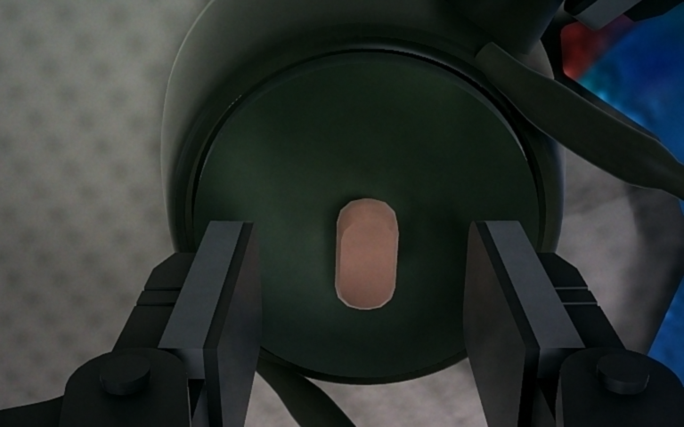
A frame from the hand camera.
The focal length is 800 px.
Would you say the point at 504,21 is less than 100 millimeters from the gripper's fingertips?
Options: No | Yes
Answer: Yes
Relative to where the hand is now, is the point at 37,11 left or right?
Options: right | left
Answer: left
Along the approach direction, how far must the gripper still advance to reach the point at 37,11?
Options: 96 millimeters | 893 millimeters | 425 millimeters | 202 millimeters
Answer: 96 millimeters
